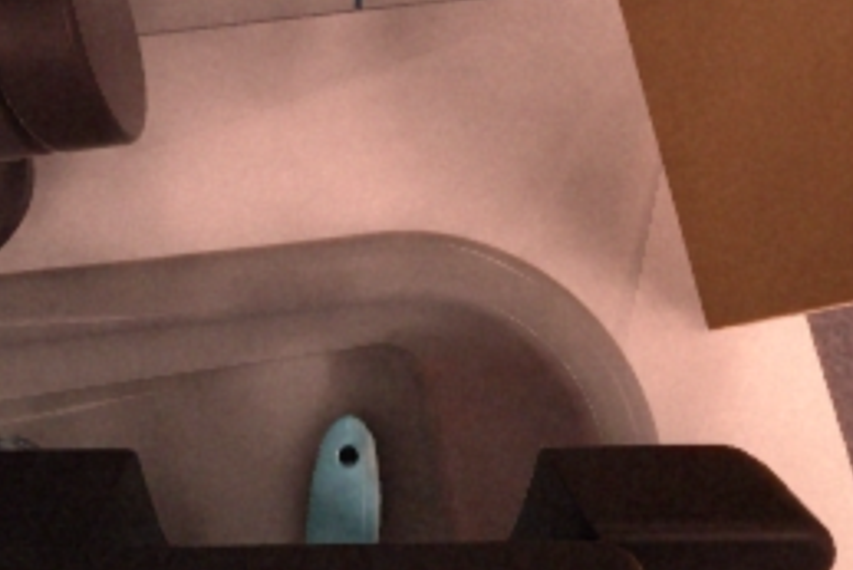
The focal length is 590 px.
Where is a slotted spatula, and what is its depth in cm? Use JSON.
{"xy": [347, 499], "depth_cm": 15.1}
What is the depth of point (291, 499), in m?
0.16
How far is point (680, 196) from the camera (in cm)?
11.3
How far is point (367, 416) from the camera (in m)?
0.17
